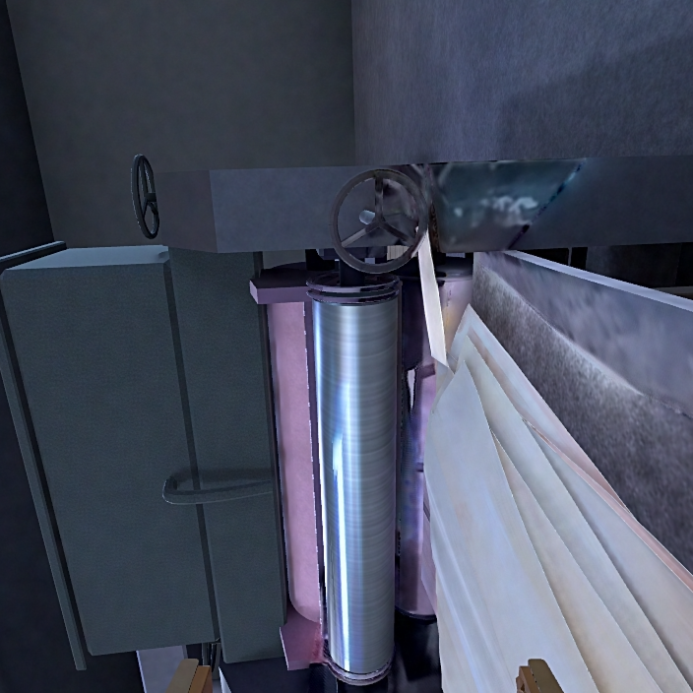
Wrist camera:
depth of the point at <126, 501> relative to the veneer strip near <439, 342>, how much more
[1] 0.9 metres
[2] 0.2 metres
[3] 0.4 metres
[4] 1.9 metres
3

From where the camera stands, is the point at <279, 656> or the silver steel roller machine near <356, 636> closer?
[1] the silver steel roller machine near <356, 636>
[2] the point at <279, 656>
1

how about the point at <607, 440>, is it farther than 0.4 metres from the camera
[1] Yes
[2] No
1

